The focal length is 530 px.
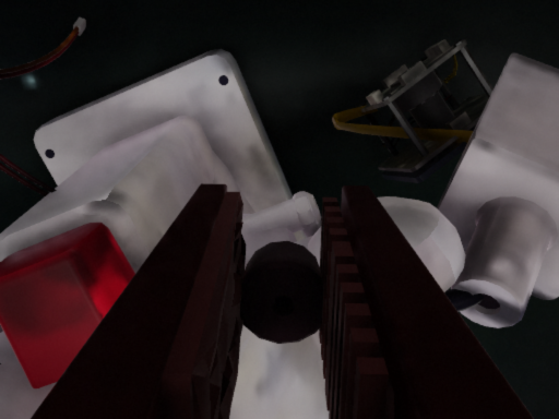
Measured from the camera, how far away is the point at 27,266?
135mm

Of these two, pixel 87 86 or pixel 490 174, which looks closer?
pixel 490 174

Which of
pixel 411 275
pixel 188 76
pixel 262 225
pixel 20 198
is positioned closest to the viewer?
pixel 411 275

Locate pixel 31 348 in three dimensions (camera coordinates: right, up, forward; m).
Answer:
(-0.065, -0.036, 0.139)

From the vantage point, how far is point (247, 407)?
0.13 m

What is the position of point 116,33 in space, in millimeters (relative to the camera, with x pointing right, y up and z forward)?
(-80, 87, 262)

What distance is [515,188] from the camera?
155 mm

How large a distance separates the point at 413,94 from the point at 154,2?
133 millimetres

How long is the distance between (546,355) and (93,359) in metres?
0.35

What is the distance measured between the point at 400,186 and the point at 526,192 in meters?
0.14

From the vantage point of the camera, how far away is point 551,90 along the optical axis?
16.8 cm

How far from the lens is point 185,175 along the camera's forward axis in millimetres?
209

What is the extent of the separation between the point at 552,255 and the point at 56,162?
0.727ft

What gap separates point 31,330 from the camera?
138 mm

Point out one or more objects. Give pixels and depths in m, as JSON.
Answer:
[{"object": "small dark purple cylinder", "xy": [282, 276], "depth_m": 0.072}]

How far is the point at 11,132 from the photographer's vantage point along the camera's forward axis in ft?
0.92

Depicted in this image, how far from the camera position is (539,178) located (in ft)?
0.49
